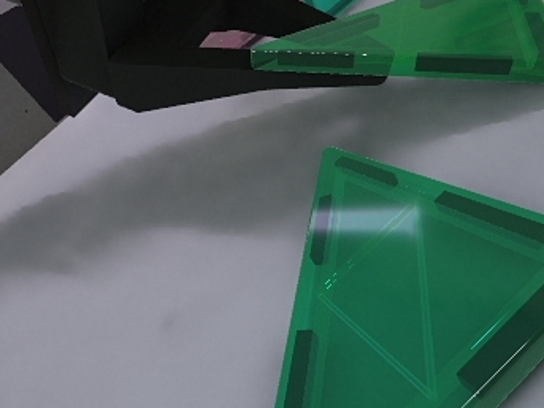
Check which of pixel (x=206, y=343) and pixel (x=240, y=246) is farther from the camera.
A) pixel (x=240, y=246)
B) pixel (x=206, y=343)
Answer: A)
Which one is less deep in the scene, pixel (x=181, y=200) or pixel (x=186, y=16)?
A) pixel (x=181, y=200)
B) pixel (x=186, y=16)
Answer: B)
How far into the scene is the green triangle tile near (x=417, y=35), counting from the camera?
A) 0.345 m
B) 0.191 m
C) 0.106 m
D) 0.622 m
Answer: C)
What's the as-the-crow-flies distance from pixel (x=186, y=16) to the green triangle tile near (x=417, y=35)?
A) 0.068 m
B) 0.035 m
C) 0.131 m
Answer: A)
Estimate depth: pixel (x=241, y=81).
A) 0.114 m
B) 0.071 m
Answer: A)
